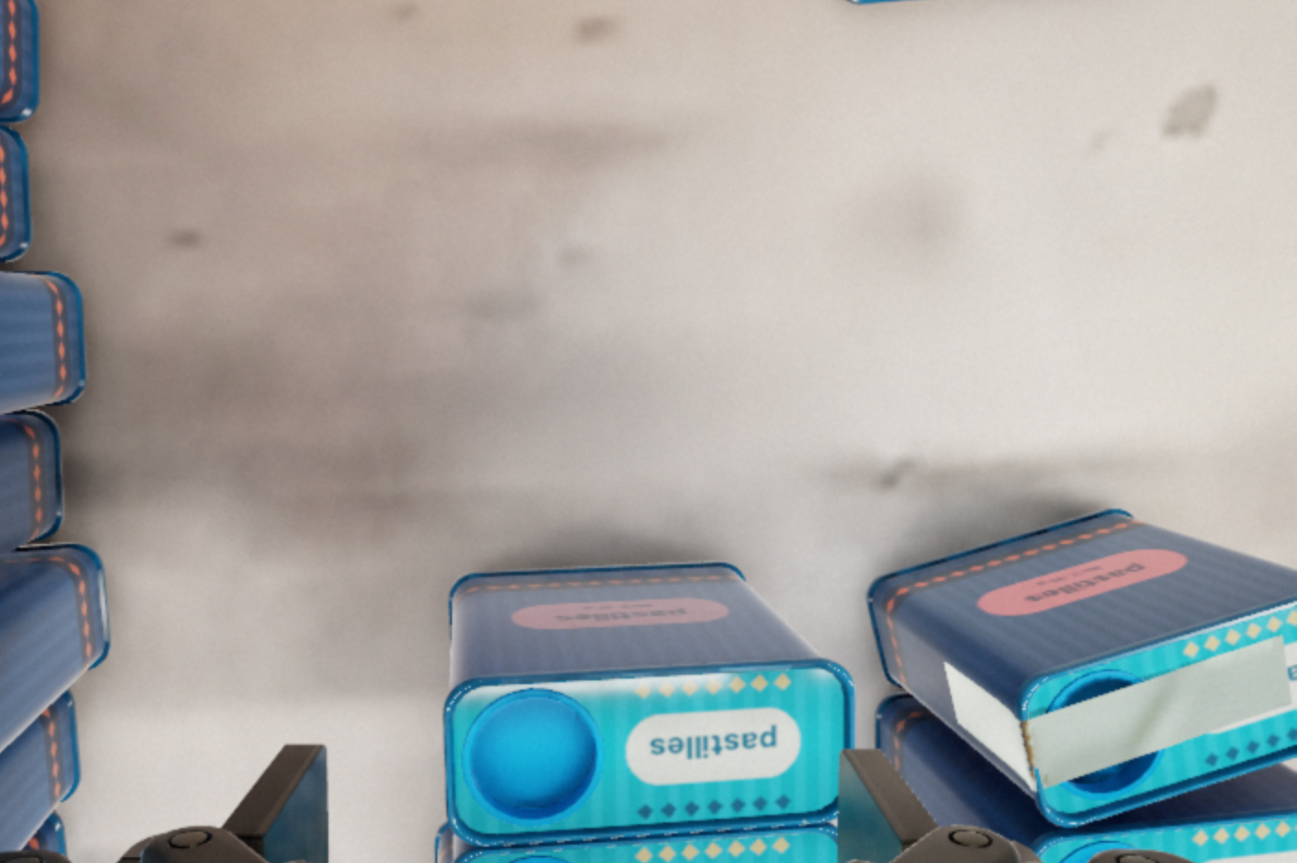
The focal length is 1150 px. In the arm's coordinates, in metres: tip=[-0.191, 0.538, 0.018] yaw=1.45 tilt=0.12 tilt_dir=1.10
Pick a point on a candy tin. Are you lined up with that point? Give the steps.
Candy tin: at (1035, 642)
Where the gripper would land: (567, 721)
Offset right in the image ≈ 0.105 m
Offset up in the image ≈ 0.009 m
Image right, in the arm's axes = (cos(yaw), sin(yaw)) = (cos(1.45), sin(1.45)) = (0.121, 0.993)
Image up, in the arm's axes = (-sin(yaw), cos(yaw)) = (-0.993, 0.121)
Move = offset right × image right + offset up × image up = 0.105 × (0.121, 0.993) + 0.009 × (-0.993, 0.121) = (0.004, 0.105) m
Goal = tip + move = (-0.191, 0.538) + (0.004, 0.105) = (-0.187, 0.643) m
Distance to move = √(0.004² + 0.105²) = 0.105 m
Lined up (within 0.02 m)? 0.105 ≥ 0.02, so no
